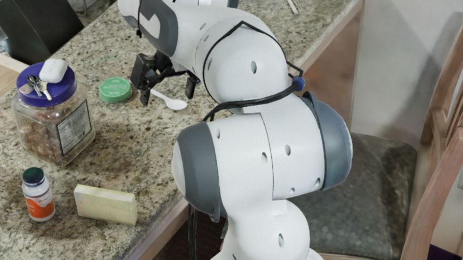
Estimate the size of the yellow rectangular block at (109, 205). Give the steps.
Actual span ≈ 11.8 cm
Edges: (75, 199), (136, 210)
Apparent span = √((136 − 75)² + (210 − 199)²) = 62 px
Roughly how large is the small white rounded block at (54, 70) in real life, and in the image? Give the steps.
Actual span ≈ 4.6 cm
Edges: (43, 65), (63, 75)
Apparent span = √((63 − 43)² + (75 − 65)²) = 22 px
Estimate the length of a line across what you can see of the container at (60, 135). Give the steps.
Actual span ≈ 15.0 cm
Edges: (18, 133), (92, 119)
Apparent span = √((92 − 18)² + (133 − 119)²) = 75 px
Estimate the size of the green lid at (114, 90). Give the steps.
Actual span ≈ 7.2 cm
Edges: (99, 90), (132, 90)
Apparent span = 132 − 99 = 33 px
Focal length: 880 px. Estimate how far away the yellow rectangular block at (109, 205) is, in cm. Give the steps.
Depth = focal length × actual span ÷ apparent span = 880 × 11.8 ÷ 62 = 167.5 cm
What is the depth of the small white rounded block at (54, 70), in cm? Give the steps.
Depth = focal length × actual span ÷ apparent span = 880 × 4.6 ÷ 22 = 184.0 cm
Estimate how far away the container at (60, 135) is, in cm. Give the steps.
Depth = focal length × actual span ÷ apparent span = 880 × 15.0 ÷ 75 = 176.0 cm
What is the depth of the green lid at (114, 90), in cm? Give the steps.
Depth = focal length × actual span ÷ apparent span = 880 × 7.2 ÷ 33 = 192.0 cm
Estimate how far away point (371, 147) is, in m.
2.246
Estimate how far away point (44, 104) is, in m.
1.672
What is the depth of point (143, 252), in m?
1.732
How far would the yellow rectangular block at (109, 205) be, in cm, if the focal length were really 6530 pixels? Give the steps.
Depth = focal length × actual span ÷ apparent span = 6530 × 11.8 ÷ 62 = 1242.8 cm
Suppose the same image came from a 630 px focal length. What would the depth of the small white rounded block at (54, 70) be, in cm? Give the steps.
Depth = focal length × actual span ÷ apparent span = 630 × 4.6 ÷ 22 = 131.7 cm
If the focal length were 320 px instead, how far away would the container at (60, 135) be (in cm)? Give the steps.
Depth = focal length × actual span ÷ apparent span = 320 × 15.0 ÷ 75 = 64.0 cm
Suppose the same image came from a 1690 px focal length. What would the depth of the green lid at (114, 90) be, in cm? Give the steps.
Depth = focal length × actual span ÷ apparent span = 1690 × 7.2 ÷ 33 = 368.7 cm
